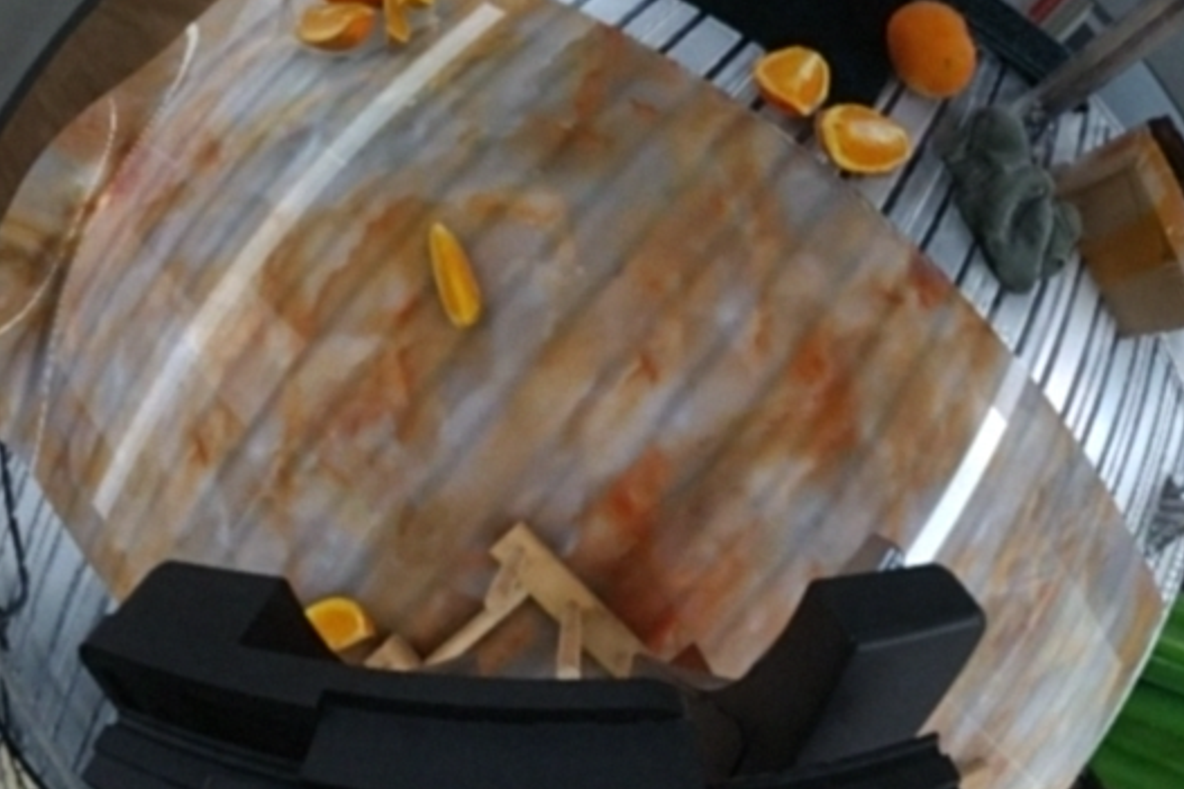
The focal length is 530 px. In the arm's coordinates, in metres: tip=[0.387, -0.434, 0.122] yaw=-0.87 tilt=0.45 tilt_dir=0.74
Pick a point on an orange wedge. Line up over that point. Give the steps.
Orange wedge: pixel (461, 311)
Spot straight below the gripper: (563, 553)
Gap right in the image: about -0.055 m
Gap up in the image: about 0.138 m
Image right, in the arm's axes = (cos(yaw), sin(yaw)) = (cos(-0.87), sin(-0.87)) = (0.645, -0.764)
Image up, in the arm's axes = (-sin(yaw), cos(yaw)) = (0.764, 0.645)
Move = gap right * image right + gap up * image up = -0.055 * (0.645, -0.764) + 0.138 * (0.764, 0.645) = (0.070, 0.131) m
New position = tip + move = (0.387, -0.434) + (0.070, 0.131) = (0.457, -0.303) m
Distance to move = sqrt(0.070^2 + 0.131^2) = 0.149 m
Lined up before moving (within 0.02 m)? 0.149 >= 0.02, so no
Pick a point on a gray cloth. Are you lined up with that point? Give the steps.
Gray cloth: pixel (1030, 214)
Spot straight below the gripper: (563, 553)
Gap right in the image: about 0.362 m
Gap up in the image: about 0.229 m
Image right, in the arm's axes = (cos(yaw), sin(yaw)) = (cos(-0.87), sin(-0.87)) = (0.645, -0.764)
Image up, in the arm's axes = (-sin(yaw), cos(yaw)) = (0.764, 0.645)
Move = gap right * image right + gap up * image up = 0.362 * (0.645, -0.764) + 0.229 * (0.764, 0.645) = (0.408, -0.129) m
New position = tip + move = (0.387, -0.434) + (0.408, -0.129) = (0.795, -0.563) m
Distance to move = sqrt(0.408^2 + (-0.129)^2) = 0.428 m
Lined up (within 0.02 m)? 0.428 >= 0.02, so no
